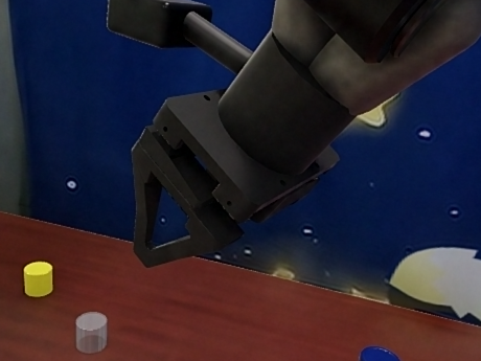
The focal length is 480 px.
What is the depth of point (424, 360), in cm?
44.6
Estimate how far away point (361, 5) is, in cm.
15.5
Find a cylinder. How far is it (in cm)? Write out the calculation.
Pixel: (89, 331)
Opposite edges: (91, 312), (91, 353)
Span in the image = 353 − 312 = 41 px
Actual span ≈ 3.4 cm
Distance = focal length × actual span / span in the image = 480 × 3.4 / 41 = 39.8 cm
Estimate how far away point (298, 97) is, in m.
0.21
